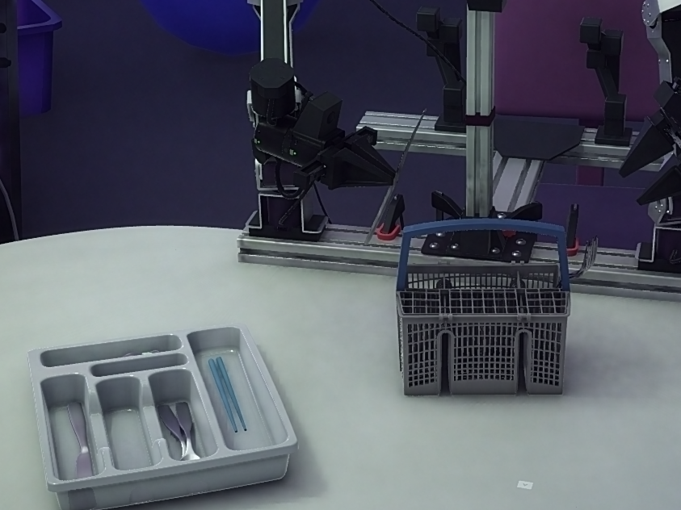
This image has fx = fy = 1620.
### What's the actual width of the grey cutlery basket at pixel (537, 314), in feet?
0.7

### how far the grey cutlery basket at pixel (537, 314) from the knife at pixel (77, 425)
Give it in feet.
1.9

